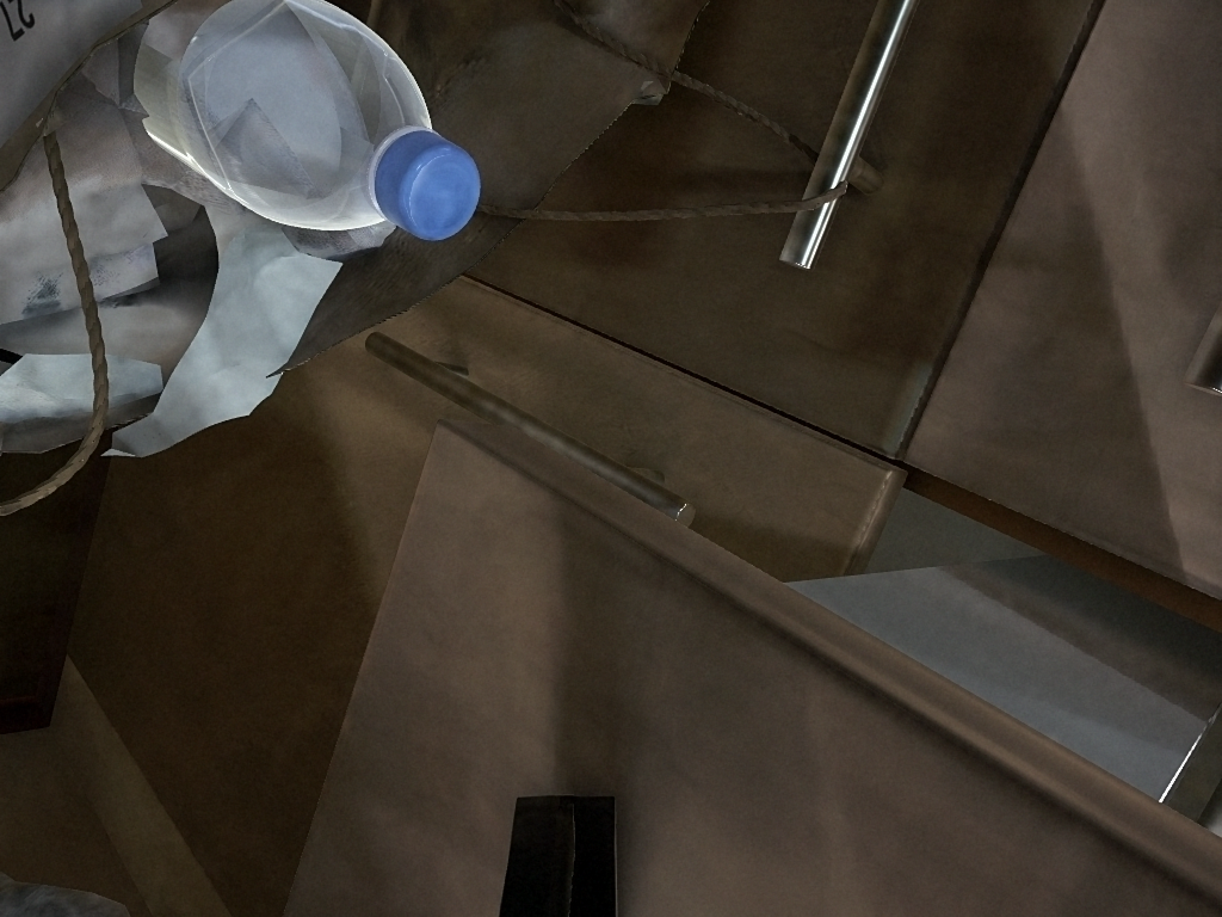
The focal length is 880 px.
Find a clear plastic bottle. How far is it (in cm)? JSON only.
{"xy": [267, 121], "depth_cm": 28.3}
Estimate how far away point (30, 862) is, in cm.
61.9
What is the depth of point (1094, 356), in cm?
26.0
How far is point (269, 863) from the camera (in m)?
0.523
